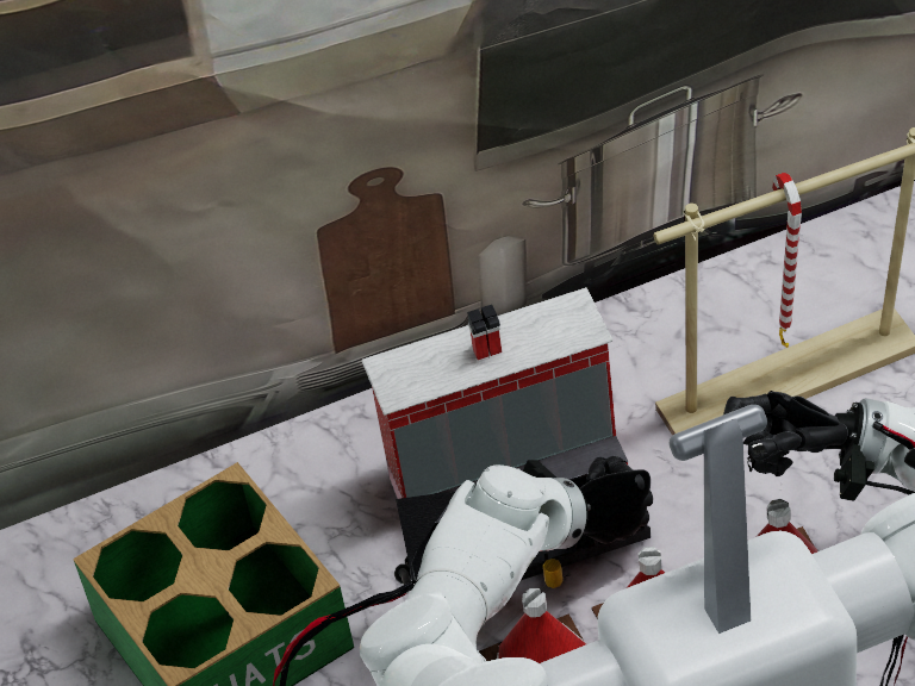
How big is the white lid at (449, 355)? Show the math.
True size ≈ 27.7 cm
Endpoints: (370, 381), (596, 308)
Apparent size = √((596 − 370)² + (381 − 308)²) = 237 px
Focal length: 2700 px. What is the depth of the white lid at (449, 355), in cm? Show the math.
Depth = focal length × true size ÷ apparent size = 2700 × 27.7 ÷ 237 = 315.6 cm
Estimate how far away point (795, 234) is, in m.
3.070
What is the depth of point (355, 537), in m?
3.245
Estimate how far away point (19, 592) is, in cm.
324.3
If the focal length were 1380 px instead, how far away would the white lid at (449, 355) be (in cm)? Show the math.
Depth = focal length × true size ÷ apparent size = 1380 × 27.7 ÷ 237 = 161.3 cm
